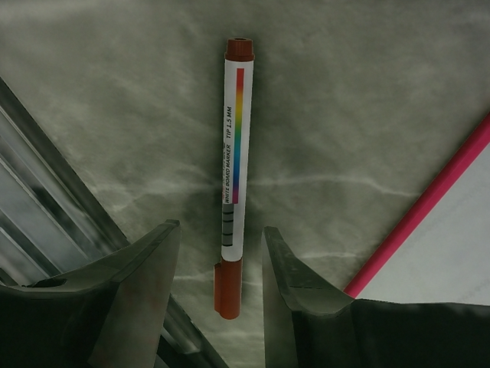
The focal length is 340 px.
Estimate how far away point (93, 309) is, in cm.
7.3
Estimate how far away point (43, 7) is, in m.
0.122
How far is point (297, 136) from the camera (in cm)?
14.1
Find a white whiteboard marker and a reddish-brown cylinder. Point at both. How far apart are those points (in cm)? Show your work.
White whiteboard marker: at (242, 100), depth: about 12.4 cm
Reddish-brown cylinder: at (229, 294), depth: about 17.4 cm
Gap in the image plane: about 8.7 cm
Depth gap = 17.4 - 12.4 = 5.0 cm
Distance = sqrt(gap in the image plane^2 + depth gap^2) = sqrt(8.7^2 + 5.0^2) = 10.0 cm
